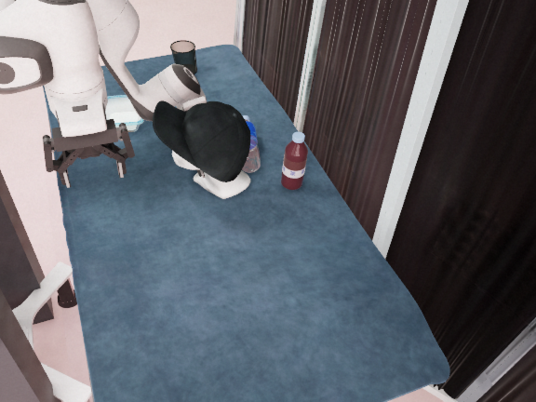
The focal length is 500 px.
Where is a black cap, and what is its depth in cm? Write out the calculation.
Position in the image: (201, 131)
Edges: (159, 102), (247, 157)
Size in pixels = sqrt((247 - 159)^2 + (157 - 102)^2) = 104 px
True size ≈ 24.7 cm
Distance = focal length * true size / size in pixels = 500 * 24.7 / 104 = 118.8 cm
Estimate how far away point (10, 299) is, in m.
1.69
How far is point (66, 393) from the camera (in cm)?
144.9
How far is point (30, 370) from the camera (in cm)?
121.0
